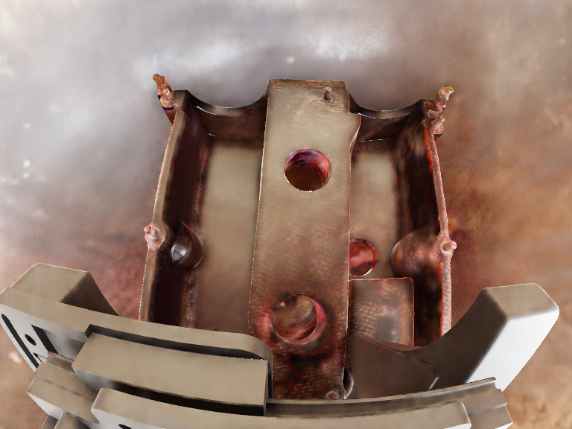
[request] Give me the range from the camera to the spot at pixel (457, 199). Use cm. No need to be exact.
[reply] 25 centimeters
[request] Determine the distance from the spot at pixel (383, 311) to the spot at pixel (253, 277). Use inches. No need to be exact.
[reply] 3 inches
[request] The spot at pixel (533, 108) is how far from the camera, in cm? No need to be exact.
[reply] 17 centimeters
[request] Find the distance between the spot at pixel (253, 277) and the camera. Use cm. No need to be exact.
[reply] 16 centimeters
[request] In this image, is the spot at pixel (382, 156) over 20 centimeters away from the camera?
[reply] yes
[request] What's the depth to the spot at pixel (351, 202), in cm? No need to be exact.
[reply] 23 centimeters
